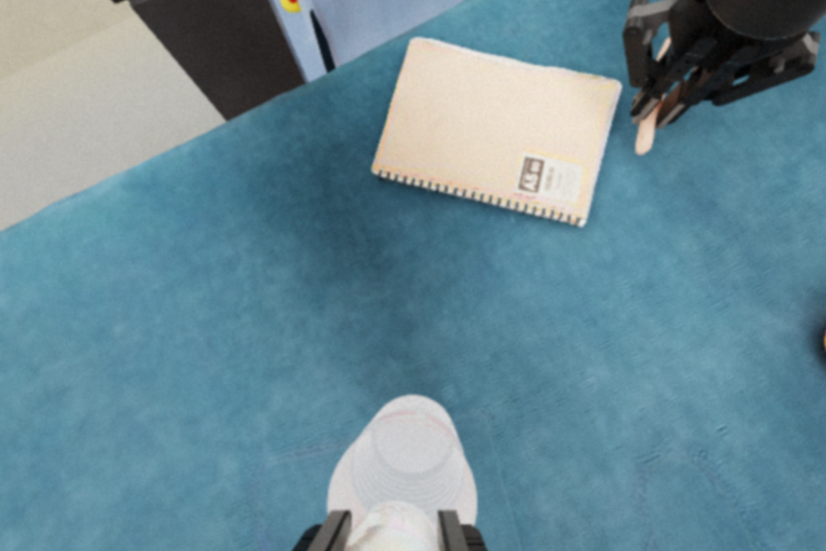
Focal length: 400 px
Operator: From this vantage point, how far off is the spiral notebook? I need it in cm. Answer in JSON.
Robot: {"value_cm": 38.8}
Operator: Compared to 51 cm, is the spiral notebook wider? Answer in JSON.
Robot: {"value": false}
